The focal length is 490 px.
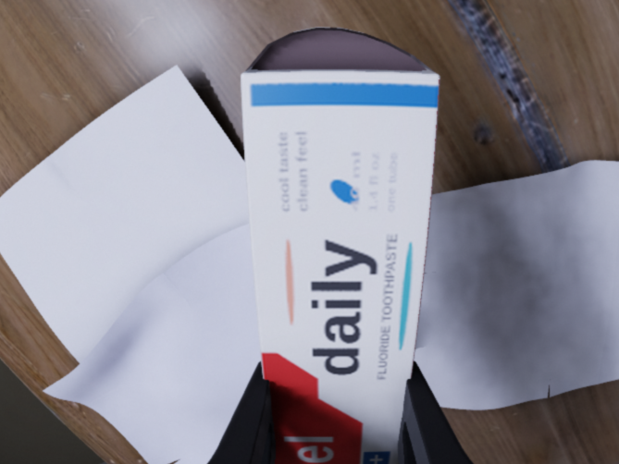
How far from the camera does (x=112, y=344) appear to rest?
338 mm

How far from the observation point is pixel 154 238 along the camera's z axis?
33.2 centimetres

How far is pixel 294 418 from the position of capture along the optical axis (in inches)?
4.48

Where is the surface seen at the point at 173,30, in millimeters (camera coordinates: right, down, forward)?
(-85, -126, 281)

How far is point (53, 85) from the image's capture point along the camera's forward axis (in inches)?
11.54

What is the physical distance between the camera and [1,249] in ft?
1.106

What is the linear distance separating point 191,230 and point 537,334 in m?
0.273

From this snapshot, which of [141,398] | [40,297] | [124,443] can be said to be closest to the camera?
[40,297]

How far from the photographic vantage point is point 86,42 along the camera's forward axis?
0.928ft

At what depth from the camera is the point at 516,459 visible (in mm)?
411

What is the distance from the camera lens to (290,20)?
278 mm

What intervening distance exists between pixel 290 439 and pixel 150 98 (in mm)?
231

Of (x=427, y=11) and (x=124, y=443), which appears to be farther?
(x=124, y=443)

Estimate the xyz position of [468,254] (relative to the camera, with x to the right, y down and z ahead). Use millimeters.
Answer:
(107, 15, 319)

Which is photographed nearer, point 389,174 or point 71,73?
point 389,174

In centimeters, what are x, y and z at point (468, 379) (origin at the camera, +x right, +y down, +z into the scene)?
(12.7, 11.8, 36.7)

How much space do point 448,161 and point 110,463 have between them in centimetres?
41.7

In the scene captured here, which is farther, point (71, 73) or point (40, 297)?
point (40, 297)

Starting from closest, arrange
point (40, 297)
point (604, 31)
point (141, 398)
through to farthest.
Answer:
point (604, 31) → point (40, 297) → point (141, 398)

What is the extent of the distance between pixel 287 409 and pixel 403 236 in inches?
2.06

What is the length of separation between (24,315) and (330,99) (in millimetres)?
383

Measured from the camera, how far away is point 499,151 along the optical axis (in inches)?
11.94

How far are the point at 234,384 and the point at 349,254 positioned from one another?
0.298 metres
